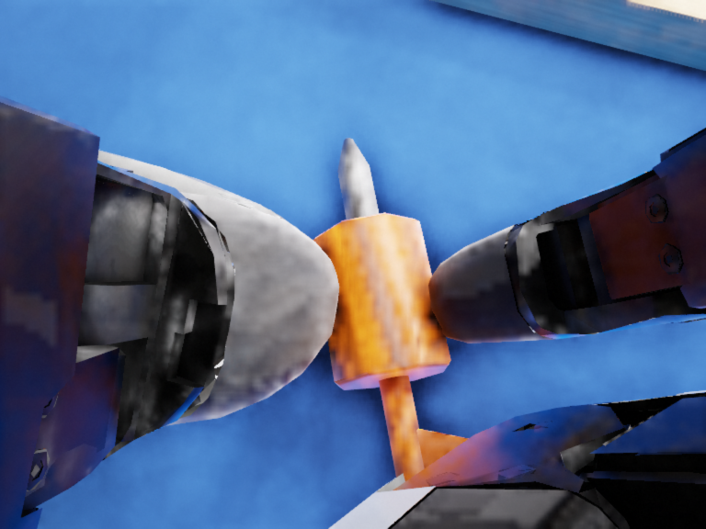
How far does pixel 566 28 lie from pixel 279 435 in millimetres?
101

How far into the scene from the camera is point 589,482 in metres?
0.040

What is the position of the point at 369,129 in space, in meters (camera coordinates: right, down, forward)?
(0.003, -0.029, 0.122)

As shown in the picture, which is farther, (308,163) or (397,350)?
(308,163)

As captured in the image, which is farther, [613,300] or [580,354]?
[580,354]

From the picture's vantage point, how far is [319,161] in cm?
12.1

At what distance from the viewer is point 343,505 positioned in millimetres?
100

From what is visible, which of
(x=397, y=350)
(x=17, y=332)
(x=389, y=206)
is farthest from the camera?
(x=389, y=206)

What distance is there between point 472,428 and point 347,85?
0.076 metres

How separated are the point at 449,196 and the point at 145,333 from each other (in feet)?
0.234

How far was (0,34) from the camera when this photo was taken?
0.138 meters

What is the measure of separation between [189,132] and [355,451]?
76mm

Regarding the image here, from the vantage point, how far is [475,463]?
4.5 centimetres

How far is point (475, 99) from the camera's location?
0.122 m

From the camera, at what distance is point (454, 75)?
12.4cm

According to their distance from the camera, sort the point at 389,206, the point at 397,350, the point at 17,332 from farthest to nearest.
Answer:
the point at 389,206
the point at 397,350
the point at 17,332

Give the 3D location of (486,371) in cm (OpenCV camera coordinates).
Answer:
(2.5, 2.0, 10.5)

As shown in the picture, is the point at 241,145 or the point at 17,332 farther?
the point at 241,145

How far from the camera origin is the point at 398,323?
88mm

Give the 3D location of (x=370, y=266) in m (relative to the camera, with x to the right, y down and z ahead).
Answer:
(0.003, 0.000, 0.091)

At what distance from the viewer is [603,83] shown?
0.121 metres

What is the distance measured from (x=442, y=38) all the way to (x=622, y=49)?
3.8 centimetres

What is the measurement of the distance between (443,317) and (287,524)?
4.7 cm
